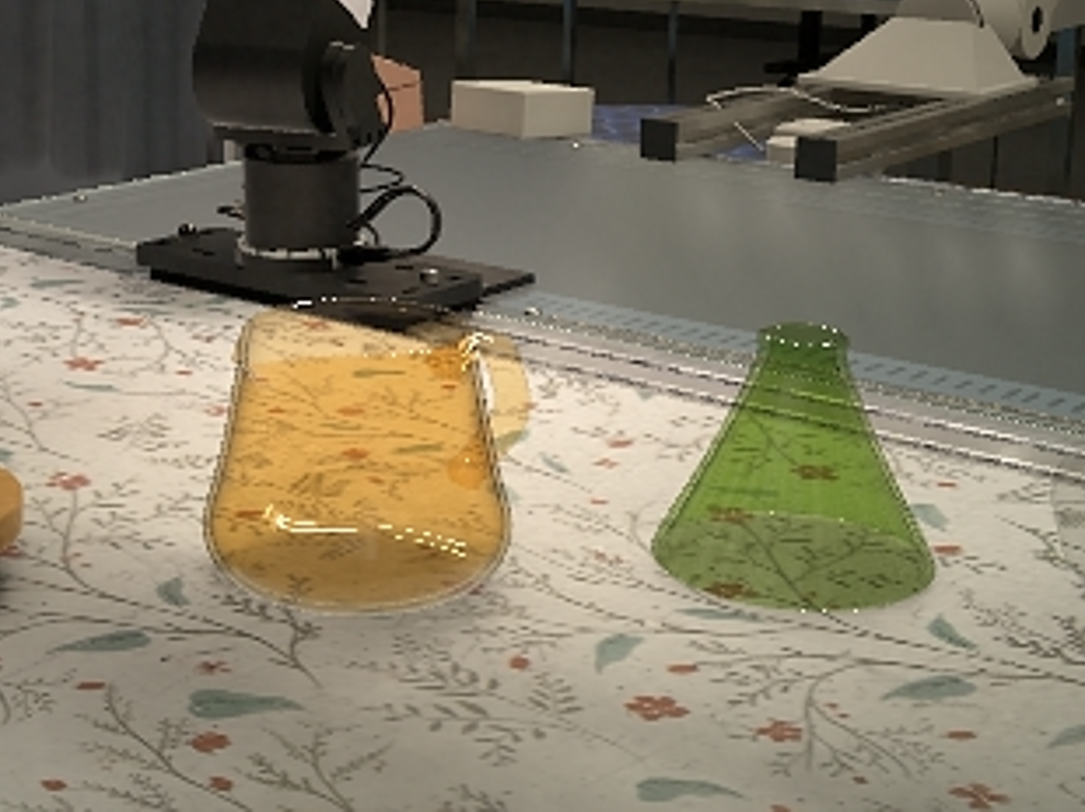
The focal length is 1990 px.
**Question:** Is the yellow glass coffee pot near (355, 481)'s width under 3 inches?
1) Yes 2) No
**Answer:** 2)

